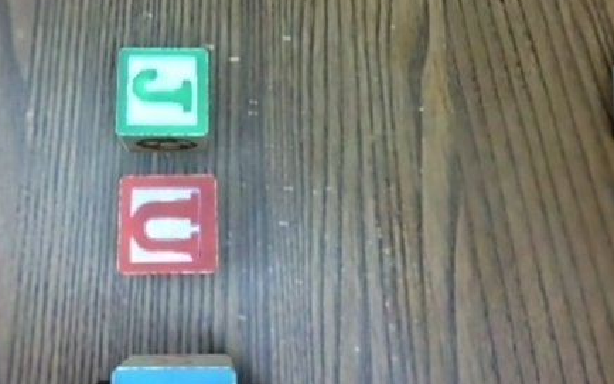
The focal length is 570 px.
Question: What distance separates the surface at x=391, y=71 from the surface at x=317, y=12?
Answer: roughly 3.7 cm

Question: Find the distance between the surface at x=402, y=189 and the camera.
Answer: roughly 22.2 cm

Question: What's the distance to the surface at x=317, y=12 from the camera position?
Answer: roughly 22.4 cm

Question: How far is the surface at x=606, y=213 from me, looking through this camera?
Answer: roughly 23.7 cm

Question: The surface at x=302, y=115 — depth?
Answer: roughly 21.8 cm

Question: Range to the surface at x=391, y=71?
Answer: roughly 22.7 cm

Question: How far away from the viewer does the surface at x=256, y=58 sit?
Answer: roughly 21.7 cm

